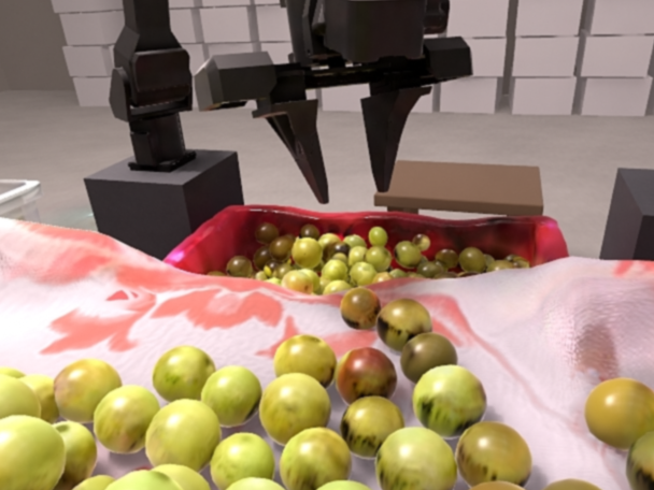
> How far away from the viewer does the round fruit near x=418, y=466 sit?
About 7.8 inches.
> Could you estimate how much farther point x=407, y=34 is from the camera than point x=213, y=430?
About 2.2 inches.
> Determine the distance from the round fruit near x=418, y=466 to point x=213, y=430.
About 3.6 inches.
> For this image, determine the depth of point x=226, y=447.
About 8.6 inches.
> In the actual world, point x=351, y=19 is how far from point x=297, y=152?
About 4.2 inches.
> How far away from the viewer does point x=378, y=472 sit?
About 8.2 inches.
